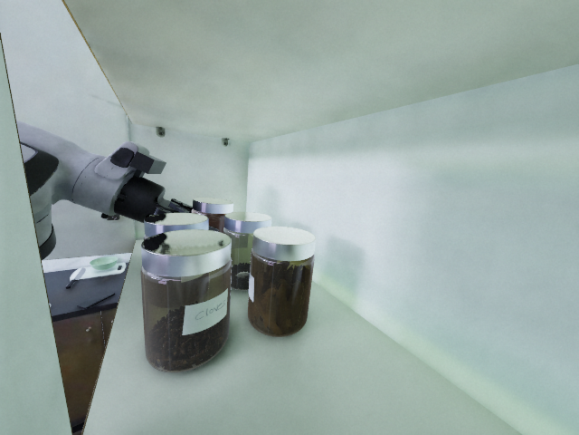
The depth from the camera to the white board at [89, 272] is 55.7 in.
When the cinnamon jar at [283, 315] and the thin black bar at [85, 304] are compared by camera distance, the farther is the thin black bar.
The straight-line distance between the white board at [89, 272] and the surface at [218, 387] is 74.8 in.
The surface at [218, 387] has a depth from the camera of 6.6 in.
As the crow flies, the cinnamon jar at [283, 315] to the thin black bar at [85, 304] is 58.9 in.
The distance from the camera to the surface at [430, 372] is 7.9 in.
